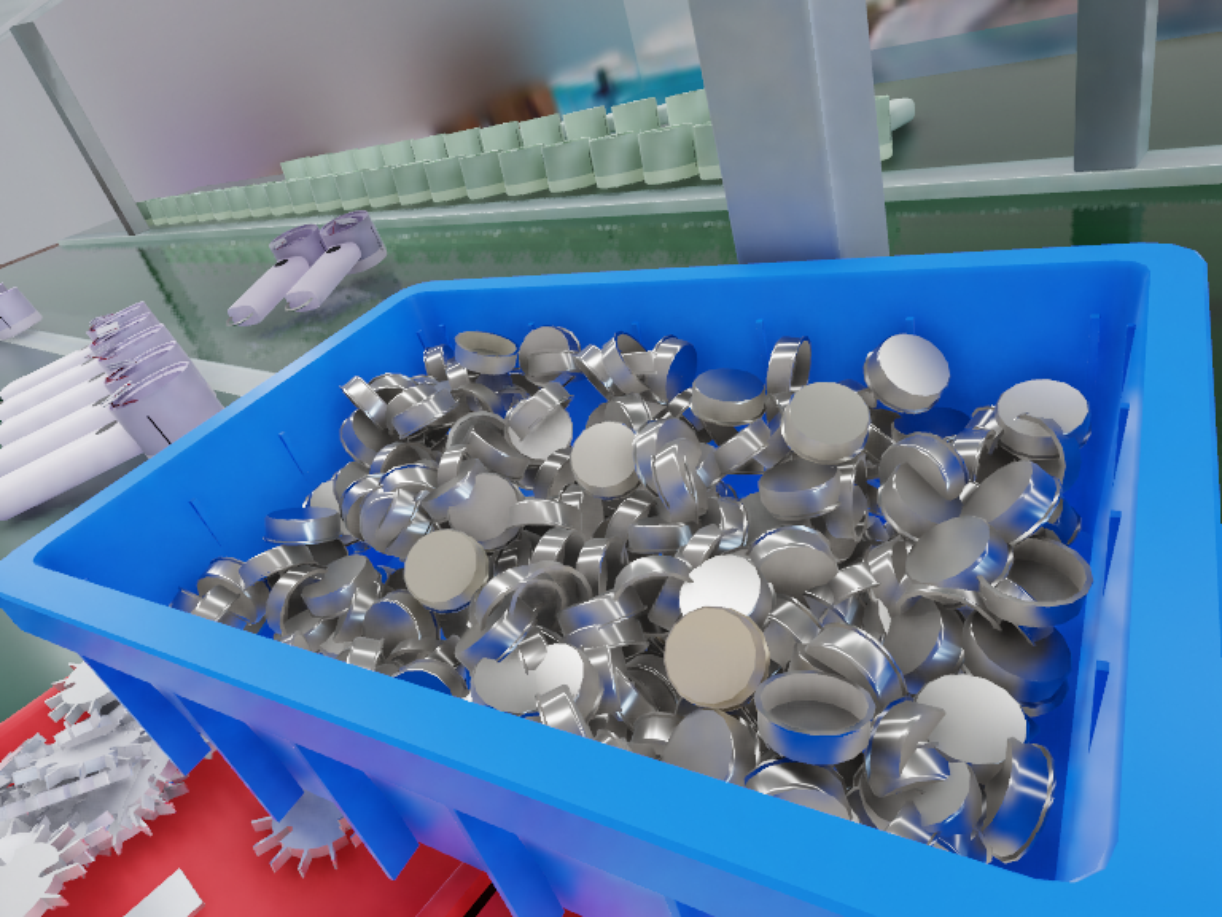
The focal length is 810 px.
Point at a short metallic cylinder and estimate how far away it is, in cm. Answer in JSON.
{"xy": [616, 476], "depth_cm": 25.0}
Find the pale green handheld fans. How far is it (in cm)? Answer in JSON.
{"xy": [490, 163], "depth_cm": 109.2}
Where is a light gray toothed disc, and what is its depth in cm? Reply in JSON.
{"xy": [43, 870], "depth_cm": 24.9}
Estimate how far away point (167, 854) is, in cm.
28.5
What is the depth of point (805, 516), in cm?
22.4
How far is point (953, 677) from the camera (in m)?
0.184
